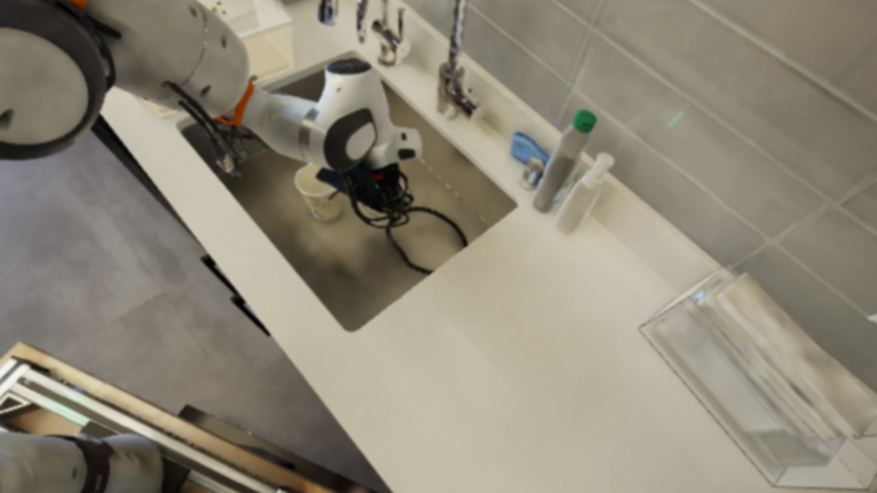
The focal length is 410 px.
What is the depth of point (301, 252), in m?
0.877
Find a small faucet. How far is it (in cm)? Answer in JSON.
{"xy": [389, 38], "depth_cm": 88.0}
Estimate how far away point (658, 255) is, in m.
0.771
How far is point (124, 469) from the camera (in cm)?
53.5
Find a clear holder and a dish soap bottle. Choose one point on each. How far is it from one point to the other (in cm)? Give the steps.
Clear holder: pixel (747, 379), depth ~ 58.1 cm
Dish soap bottle: pixel (556, 185), depth ~ 73.5 cm
Offset in the image plane ~ 38.4 cm
Depth offset = 73.5 - 58.1 = 15.4 cm
Straight-line distance = sqrt(offset in the image plane**2 + depth offset**2) = sqrt(38.4**2 + 15.4**2) = 41.4 cm
